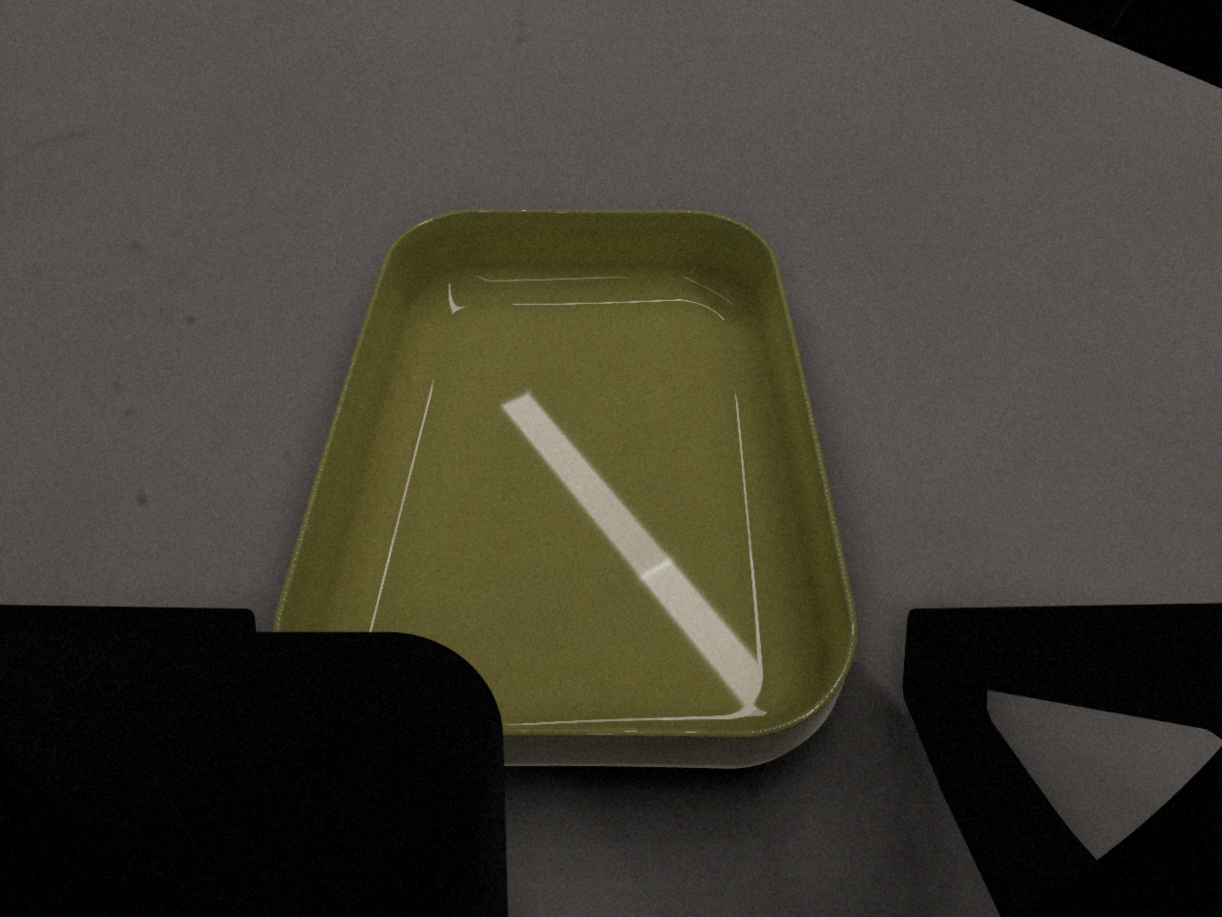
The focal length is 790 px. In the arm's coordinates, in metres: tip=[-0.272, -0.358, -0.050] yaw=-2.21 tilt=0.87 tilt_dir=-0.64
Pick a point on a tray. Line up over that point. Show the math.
Tray: at (688, 571)
Going straight down, the gripper lands at: (582, 673)
Error right in the image ≈ 0.018 m
Error up in the image ≈ 0.019 m
Image right, in the arm's axes = (cos(yaw), sin(yaw)) = (cos(-2.21), sin(-2.21)) = (-0.597, -0.803)
Image up, in the arm's axes = (-sin(yaw), cos(yaw)) = (0.803, -0.597)
Move = error right · image right + error up · image up = 0.018 · (-0.597, -0.803) + 0.019 · (0.803, -0.597) = (0.005, -0.026) m
Target = tip + move = (-0.272, -0.358) + (0.005, -0.026) = (-0.267, -0.384) m
Distance to move = √(0.005² + (-0.026)²) = 0.026 m
Lined up before the move (within 0.02 m)? 0.026 ≥ 0.02, so no
